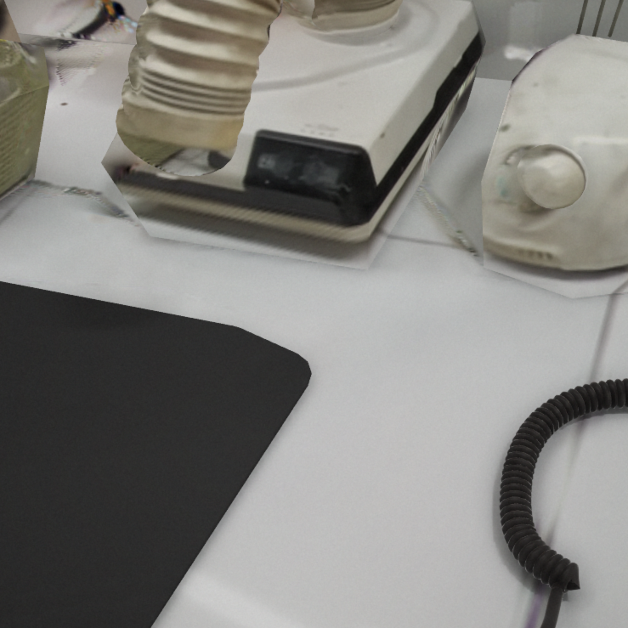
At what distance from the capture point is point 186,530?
1.483ft

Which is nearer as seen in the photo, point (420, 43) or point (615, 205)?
point (615, 205)

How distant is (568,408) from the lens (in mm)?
464

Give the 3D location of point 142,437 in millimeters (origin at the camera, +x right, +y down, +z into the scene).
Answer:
(-93, 67, 501)

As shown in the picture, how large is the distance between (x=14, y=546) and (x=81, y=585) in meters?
0.05

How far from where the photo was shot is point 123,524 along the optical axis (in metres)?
0.46

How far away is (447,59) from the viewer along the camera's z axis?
0.63 metres

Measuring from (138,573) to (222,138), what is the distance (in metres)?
0.22

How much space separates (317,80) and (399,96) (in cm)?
5.7

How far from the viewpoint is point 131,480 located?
48.0 centimetres

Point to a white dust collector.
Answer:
(279, 164)

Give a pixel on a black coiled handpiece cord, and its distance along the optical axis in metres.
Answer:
[610, 395], 0.467 metres

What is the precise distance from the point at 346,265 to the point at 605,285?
158mm

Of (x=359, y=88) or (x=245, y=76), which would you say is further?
(x=359, y=88)

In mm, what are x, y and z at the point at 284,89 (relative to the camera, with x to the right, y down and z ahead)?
(-19, -144, 601)

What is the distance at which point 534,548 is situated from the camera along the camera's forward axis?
1.332ft

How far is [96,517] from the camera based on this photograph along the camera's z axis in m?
0.47

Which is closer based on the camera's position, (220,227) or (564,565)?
(564,565)

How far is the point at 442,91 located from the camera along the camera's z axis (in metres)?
0.62
